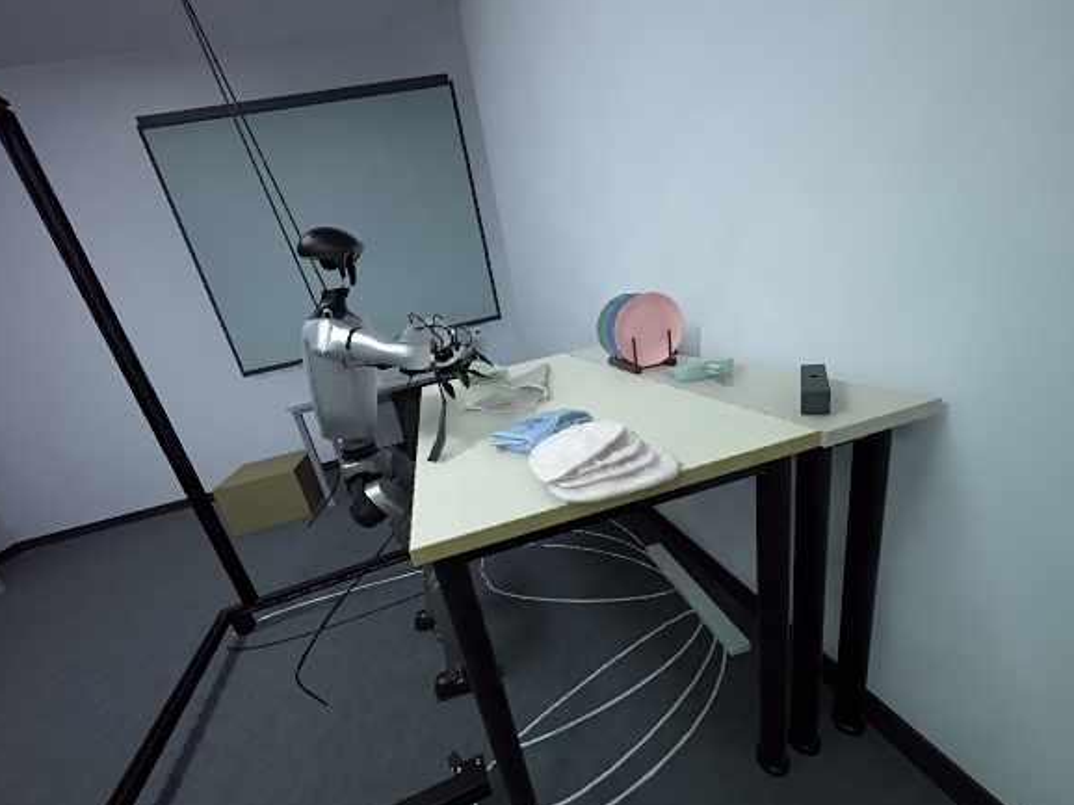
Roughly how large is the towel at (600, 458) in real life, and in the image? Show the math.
True size: about 19.1 cm
Opposite edges: (535, 475), (653, 446)
Size in pixels = sqrt((653 - 535)^2 + (475 - 446)^2) = 122 px
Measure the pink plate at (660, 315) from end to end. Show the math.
True size: about 20.0 cm
Opposite edges: (649, 292), (649, 366)
Size in pixels = 366 - 292 = 74 px
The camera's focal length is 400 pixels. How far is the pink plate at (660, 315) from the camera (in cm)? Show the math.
Distance from the camera = focal length * true size / size in pixels = 400 * 20.0 / 74 = 108.1 cm
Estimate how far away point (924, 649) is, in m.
0.746
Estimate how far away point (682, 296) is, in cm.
116.8
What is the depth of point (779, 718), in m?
0.792
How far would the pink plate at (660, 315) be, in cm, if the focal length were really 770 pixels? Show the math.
Distance from the camera = focal length * true size / size in pixels = 770 * 20.0 / 74 = 208.1 cm
